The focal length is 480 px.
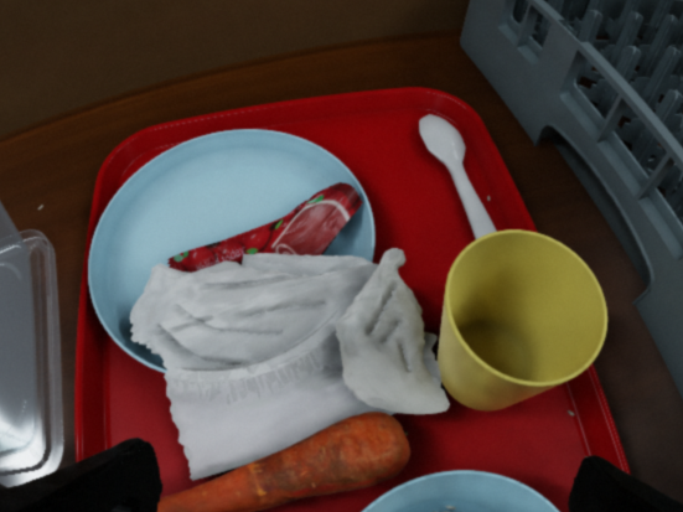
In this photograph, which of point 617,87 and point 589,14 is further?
point 589,14

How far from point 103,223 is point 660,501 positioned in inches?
12.88

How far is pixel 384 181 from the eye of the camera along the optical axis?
1.123 feet

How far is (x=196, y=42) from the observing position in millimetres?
398

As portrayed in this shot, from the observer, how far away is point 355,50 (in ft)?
1.44

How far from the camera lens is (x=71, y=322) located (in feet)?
0.95

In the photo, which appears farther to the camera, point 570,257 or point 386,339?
point 386,339

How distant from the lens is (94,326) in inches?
10.85

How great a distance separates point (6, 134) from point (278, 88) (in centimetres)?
28.1

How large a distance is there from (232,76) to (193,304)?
256 millimetres

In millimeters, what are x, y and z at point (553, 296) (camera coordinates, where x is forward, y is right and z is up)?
(232, 109, -21)

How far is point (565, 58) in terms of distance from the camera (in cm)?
30.4

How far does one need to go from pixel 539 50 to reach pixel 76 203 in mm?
388

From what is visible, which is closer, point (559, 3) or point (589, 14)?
point (589, 14)

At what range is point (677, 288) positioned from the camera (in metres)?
0.25

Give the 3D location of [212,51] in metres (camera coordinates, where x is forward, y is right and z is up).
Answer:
(0.412, -0.121, 0.190)

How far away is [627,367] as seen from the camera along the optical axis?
0.878 ft
